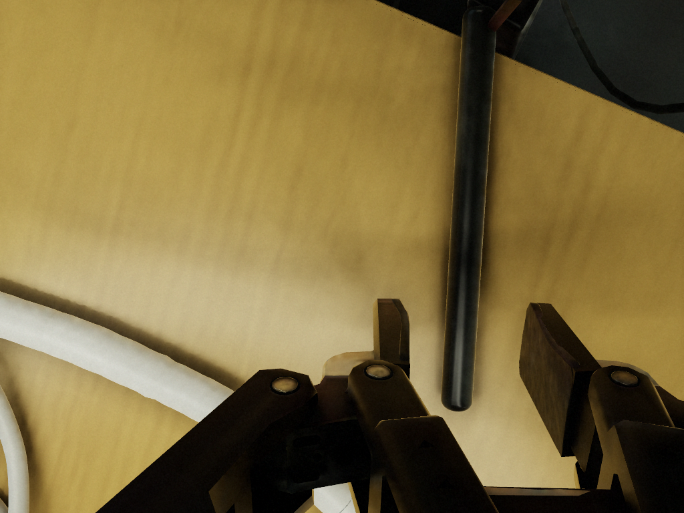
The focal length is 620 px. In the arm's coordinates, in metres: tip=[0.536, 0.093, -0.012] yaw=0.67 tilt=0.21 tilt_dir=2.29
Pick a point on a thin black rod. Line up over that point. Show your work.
Thin black rod: pixel (463, 252)
Spot straight below the gripper: (448, 313)
Error right in the picture ≈ 0.003 m
Error up in the picture ≈ 0.020 m
Picture right, in the arm's axes = (cos(yaw), sin(yaw)) = (cos(0.67), sin(0.67)) = (0.784, 0.621)
Picture up, in the arm's axes = (-sin(yaw), cos(yaw)) = (-0.621, 0.784)
Move = error right · picture right + error up · picture up = 0.003 · (0.784, 0.621) + 0.020 · (-0.621, 0.784) = (-0.010, 0.018) m
New position = tip + move = (0.536, 0.093) + (-0.010, 0.018) = (0.526, 0.111) m
Length of the move = √((-0.010)² + 0.018²) = 0.021 m
Lined up to begin with (within 0.02 m)? 0.021 ≥ 0.02, so no
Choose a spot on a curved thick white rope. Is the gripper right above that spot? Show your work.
Curved thick white rope: pixel (190, 397)
Spot straight below the gripper: (448, 313)
Error right in the picture ≈ -0.079 m
Error up in the picture ≈ -0.028 m
Picture right, in the arm's axes = (cos(yaw), sin(yaw)) = (cos(0.67), sin(0.67)) = (0.784, 0.621)
Picture up, in the arm's axes = (-sin(yaw), cos(yaw)) = (-0.621, 0.784)
Move = error right · picture right + error up · picture up = -0.079 · (0.784, 0.621) + (-0.028) · (-0.621, 0.784) = (-0.045, -0.071) m
New position = tip + move = (0.536, 0.093) + (-0.045, -0.071) = (0.491, 0.022) m
Length of the move = √((-0.045)² + (-0.071)²) = 0.084 m
Lined up (within 0.02 m)? 0.084 ≥ 0.02, so no
